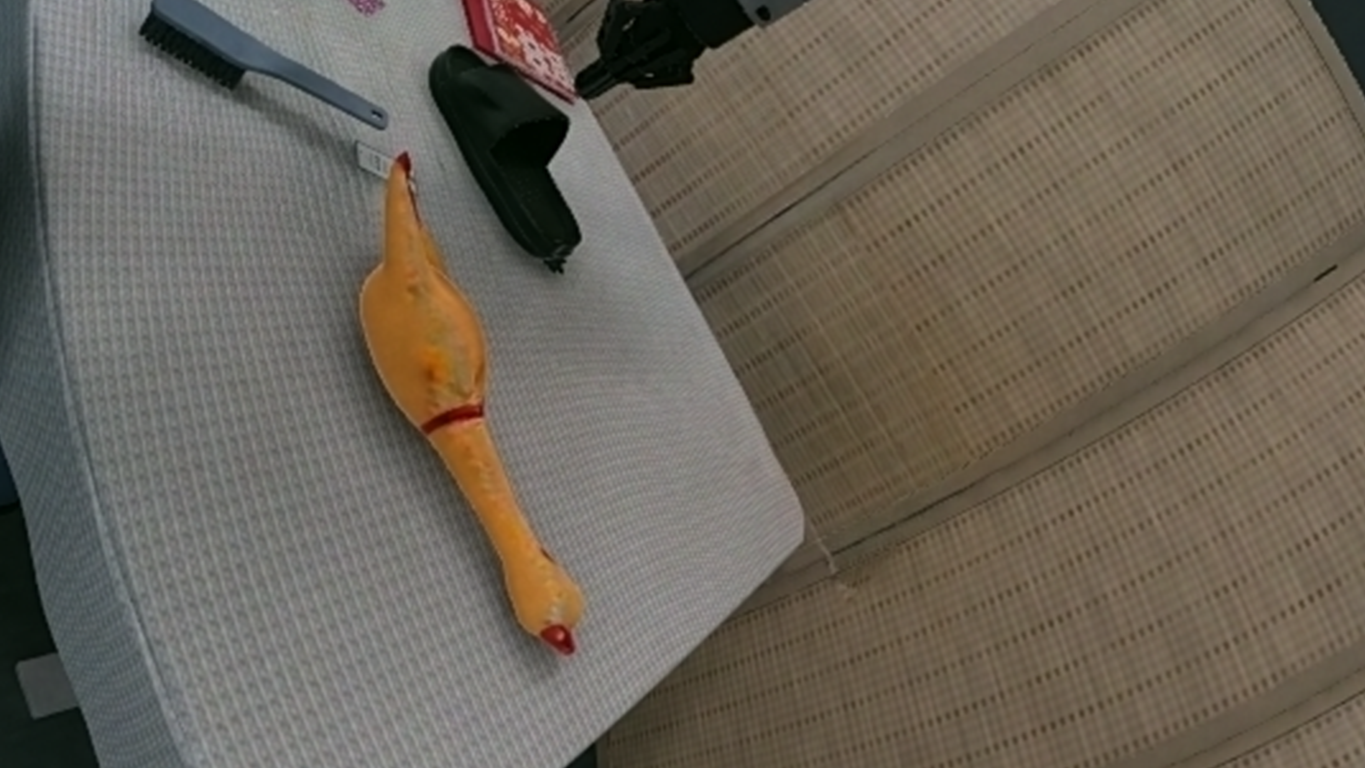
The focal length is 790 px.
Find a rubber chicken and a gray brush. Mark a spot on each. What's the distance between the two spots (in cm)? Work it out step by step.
Rubber chicken: pixel (404, 315), depth: about 46.3 cm
Gray brush: pixel (174, 34), depth: about 45.5 cm
Offset across the image: about 28.1 cm
Depth offset = 46.3 - 45.5 = 0.8 cm
Distance = sqrt(offset across the image^2 + depth offset^2) = sqrt(28.1^2 + 0.8^2) = 28.1 cm
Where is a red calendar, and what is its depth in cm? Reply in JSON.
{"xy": [514, 34], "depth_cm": 94.8}
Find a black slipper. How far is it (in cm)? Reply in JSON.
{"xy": [511, 164], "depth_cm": 75.8}
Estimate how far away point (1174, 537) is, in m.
0.881
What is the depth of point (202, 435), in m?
0.367
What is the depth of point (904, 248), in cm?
109.4
